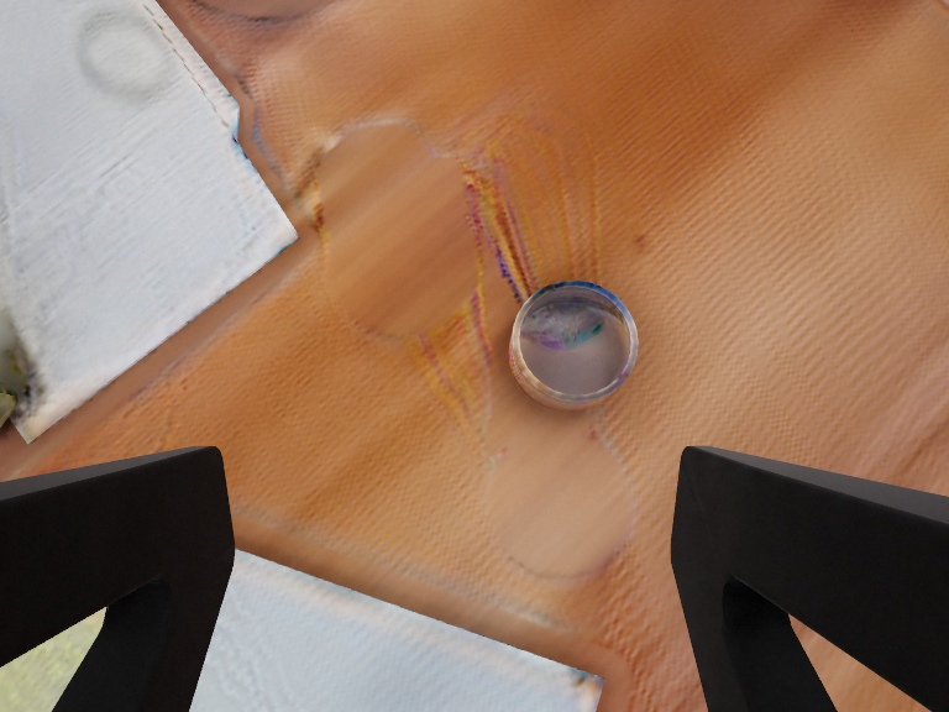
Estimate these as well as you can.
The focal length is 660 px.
Estimate the small round cap at <559, 334>'s real width, not how big it looks in the image. Answer in cm.

2.7 cm.

